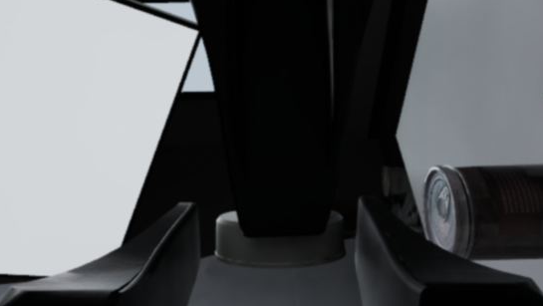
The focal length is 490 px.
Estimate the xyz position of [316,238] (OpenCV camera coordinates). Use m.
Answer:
(0.012, 0.022, 0.130)

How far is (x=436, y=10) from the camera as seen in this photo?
68.6cm

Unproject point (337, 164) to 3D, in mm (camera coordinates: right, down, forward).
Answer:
(16, 3, 121)

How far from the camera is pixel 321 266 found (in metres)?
0.93

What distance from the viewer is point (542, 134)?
1.430 ft

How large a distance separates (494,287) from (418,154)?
744mm

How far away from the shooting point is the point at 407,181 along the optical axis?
1213 millimetres

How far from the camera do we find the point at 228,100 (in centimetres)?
11.7

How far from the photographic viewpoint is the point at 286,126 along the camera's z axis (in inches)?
4.78

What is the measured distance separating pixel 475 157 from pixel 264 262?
51.4 cm

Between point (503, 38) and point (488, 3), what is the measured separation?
2.14 inches

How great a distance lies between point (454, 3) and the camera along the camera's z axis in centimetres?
62.0

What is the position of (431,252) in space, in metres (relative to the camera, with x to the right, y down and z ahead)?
(0.035, 0.021, 0.107)

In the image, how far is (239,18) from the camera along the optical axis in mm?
120

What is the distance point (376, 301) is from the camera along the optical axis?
0.392 feet
